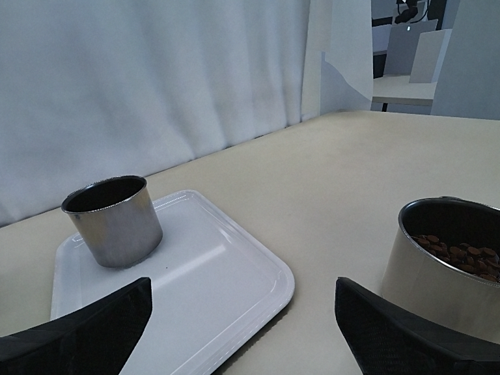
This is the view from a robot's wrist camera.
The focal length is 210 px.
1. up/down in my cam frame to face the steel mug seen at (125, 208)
up
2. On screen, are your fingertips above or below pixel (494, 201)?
below
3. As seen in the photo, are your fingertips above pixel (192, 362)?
yes
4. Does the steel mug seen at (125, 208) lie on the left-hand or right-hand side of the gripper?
left
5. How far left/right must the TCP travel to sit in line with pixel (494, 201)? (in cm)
right by 32.2
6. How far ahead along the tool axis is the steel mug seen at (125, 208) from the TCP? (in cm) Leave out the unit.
10.5
